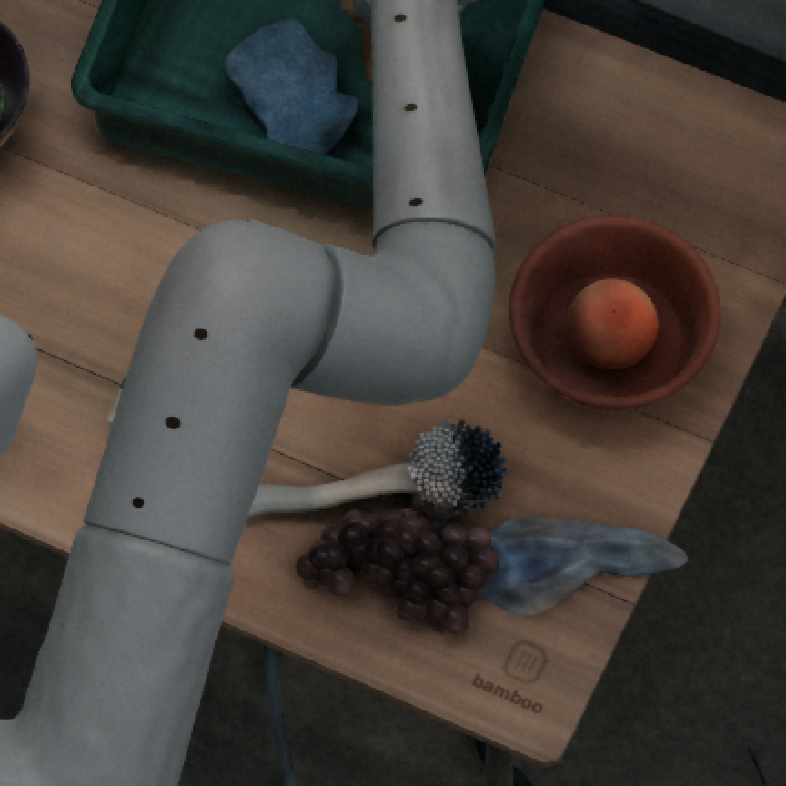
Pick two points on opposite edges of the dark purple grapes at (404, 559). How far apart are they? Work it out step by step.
True size ≈ 13.4 cm
Opposite edges: (322, 529), (482, 588)
Apparent size = sqrt((482 - 322)^2 + (588 - 529)^2) = 171 px
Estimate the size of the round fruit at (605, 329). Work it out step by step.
True size ≈ 7.1 cm
Opposite edges: (580, 355), (643, 292)
Apparent size = sqrt((643 - 580)^2 + (355 - 292)^2) = 89 px
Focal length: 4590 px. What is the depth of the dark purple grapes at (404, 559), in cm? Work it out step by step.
Depth = focal length * true size / apparent size = 4590 * 13.4 / 171 = 359.7 cm
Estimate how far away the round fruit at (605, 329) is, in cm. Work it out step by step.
Depth = focal length * true size / apparent size = 4590 * 7.1 / 89 = 366.2 cm
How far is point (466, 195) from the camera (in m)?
3.310
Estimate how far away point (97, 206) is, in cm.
373.6
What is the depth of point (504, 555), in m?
3.590
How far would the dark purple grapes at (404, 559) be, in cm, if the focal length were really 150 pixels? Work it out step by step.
Depth = focal length * true size / apparent size = 150 * 13.4 / 171 = 11.8 cm
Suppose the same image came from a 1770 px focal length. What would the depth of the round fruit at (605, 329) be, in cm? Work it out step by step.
Depth = focal length * true size / apparent size = 1770 * 7.1 / 89 = 141.2 cm
